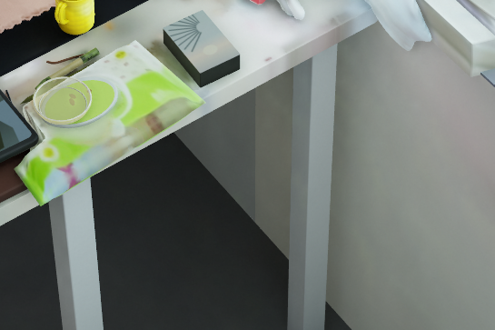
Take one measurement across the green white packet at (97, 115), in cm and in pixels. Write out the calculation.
Actual span ~ 22.4 cm
Opposite edges: (13, 168), (170, 70)
Apparent span = sqrt((170 - 13)**2 + (168 - 70)**2) = 185 px
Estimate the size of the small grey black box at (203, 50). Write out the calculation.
Actual span ~ 9.0 cm
Opposite edges: (179, 20), (224, 76)
Apparent span = sqrt((224 - 179)**2 + (76 - 20)**2) = 72 px
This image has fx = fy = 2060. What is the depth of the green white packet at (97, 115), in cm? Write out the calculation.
Distance from the camera = focal length * actual span / apparent span = 2060 * 22.4 / 185 = 249.4 cm
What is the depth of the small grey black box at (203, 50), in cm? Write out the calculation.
Distance from the camera = focal length * actual span / apparent span = 2060 * 9.0 / 72 = 257.5 cm
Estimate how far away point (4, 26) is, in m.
2.509
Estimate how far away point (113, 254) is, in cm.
317.2
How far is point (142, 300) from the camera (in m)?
3.110
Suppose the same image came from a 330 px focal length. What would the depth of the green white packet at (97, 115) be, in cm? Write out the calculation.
Distance from the camera = focal length * actual span / apparent span = 330 * 22.4 / 185 = 40.0 cm
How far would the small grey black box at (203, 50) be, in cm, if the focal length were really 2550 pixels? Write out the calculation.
Distance from the camera = focal length * actual span / apparent span = 2550 * 9.0 / 72 = 318.8 cm
